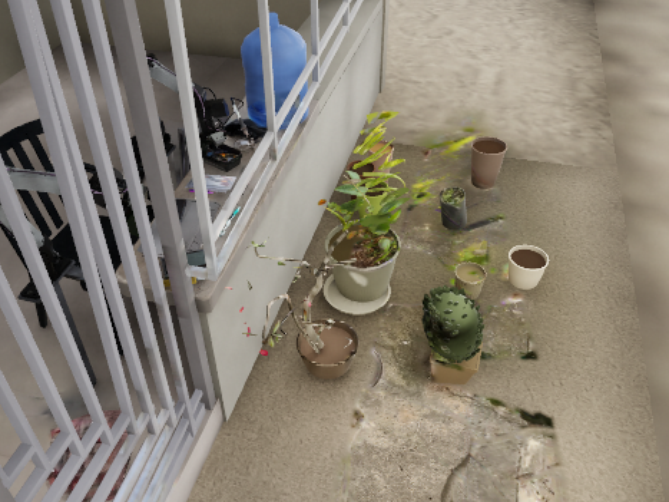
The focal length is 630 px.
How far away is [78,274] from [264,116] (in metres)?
1.094

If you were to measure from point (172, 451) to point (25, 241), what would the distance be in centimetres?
112.1

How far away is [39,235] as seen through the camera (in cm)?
200.0

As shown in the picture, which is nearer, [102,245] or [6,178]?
[6,178]

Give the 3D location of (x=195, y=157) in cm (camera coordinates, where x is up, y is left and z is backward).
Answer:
(25.0, 37.1, -167.3)

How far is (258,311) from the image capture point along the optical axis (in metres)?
2.702

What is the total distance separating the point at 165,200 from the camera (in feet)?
5.779

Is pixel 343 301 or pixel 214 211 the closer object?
pixel 214 211

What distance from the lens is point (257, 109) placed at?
2.851 meters

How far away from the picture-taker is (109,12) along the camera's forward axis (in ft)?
4.710

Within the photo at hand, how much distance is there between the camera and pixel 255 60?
269.1 cm

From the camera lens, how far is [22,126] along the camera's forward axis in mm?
2428

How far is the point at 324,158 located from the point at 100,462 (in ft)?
7.043

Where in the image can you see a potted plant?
(317,359)

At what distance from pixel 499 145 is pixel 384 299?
128.6cm

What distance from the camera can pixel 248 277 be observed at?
2498mm

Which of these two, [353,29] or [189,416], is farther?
[353,29]

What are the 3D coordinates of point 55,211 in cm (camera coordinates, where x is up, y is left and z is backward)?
(16.6, 117.7, -263.2)
